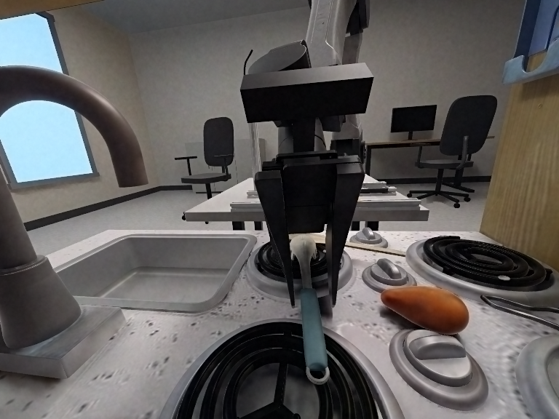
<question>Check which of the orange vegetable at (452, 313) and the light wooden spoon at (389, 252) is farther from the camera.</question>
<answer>The light wooden spoon.</answer>
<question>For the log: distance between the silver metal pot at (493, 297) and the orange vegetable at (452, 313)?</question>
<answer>0.027 m.</answer>
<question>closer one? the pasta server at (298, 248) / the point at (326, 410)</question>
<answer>The point at (326, 410).</answer>
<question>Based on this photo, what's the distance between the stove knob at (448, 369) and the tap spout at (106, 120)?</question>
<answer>0.268 m.</answer>
